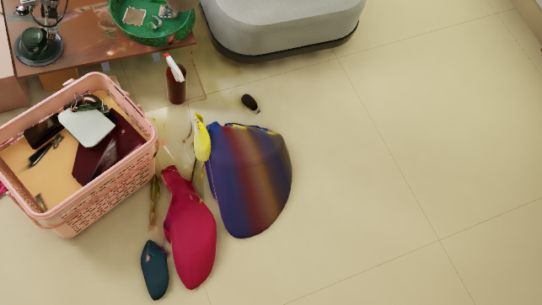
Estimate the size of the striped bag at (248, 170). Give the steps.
Physical size ≈ 39.2 cm
Endpoints: (229, 123), (271, 224)
Apparent size = √((271 − 229)² + (224 − 123)²) = 109 px
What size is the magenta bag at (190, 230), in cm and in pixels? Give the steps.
Physical size ≈ 39.6 cm
Endpoints: (169, 166), (206, 278)
Apparent size = √((206 − 169)² + (278 − 166)²) = 118 px
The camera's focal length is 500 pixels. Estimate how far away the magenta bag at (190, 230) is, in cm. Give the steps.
Depth = focal length × physical size ÷ apparent size = 500 × 39.6 ÷ 118 = 167.8 cm
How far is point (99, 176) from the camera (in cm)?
140.4
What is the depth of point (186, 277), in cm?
153.6
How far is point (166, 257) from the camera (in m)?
1.58
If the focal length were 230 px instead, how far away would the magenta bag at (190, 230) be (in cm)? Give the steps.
Depth = focal length × physical size ÷ apparent size = 230 × 39.6 ÷ 118 = 77.2 cm
